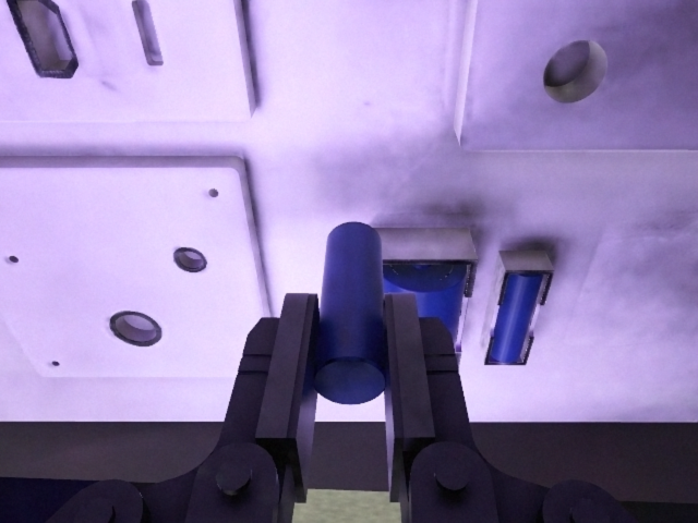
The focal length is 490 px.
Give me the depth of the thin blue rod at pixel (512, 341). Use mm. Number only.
205

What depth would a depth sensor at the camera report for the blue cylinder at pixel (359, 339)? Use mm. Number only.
103

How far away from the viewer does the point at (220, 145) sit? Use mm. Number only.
170

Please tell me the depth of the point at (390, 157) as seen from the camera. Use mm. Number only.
171

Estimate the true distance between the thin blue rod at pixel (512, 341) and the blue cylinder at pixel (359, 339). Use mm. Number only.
123

